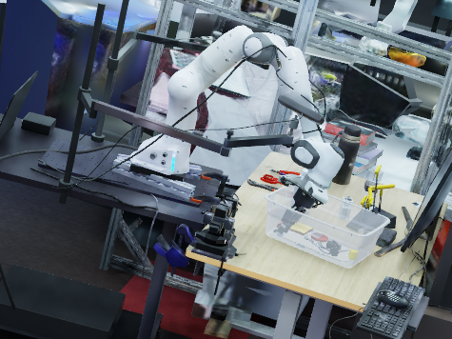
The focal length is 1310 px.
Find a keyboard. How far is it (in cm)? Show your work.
Pixel: (386, 326)
Endpoints: (372, 299), (410, 319)
Size in pixels = sqrt((410 - 372)**2 + (319 - 299)**2) = 43 px
True size ~ 14.3 cm
Depth = focal length * true size / size in pixels = 1310 * 14.3 / 43 = 435.7 cm
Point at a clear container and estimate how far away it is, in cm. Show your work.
Pixel: (335, 235)
Endpoints: (267, 203), (374, 246)
Size in pixels = sqrt((374 - 267)**2 + (246 - 203)**2) = 115 px
True size ~ 40.4 cm
Depth = focal length * true size / size in pixels = 1310 * 40.4 / 115 = 460.2 cm
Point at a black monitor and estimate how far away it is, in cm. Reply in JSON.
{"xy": [448, 168], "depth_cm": 437.1}
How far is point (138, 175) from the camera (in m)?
4.84
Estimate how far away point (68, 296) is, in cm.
518.2
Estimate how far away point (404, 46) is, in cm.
542.4
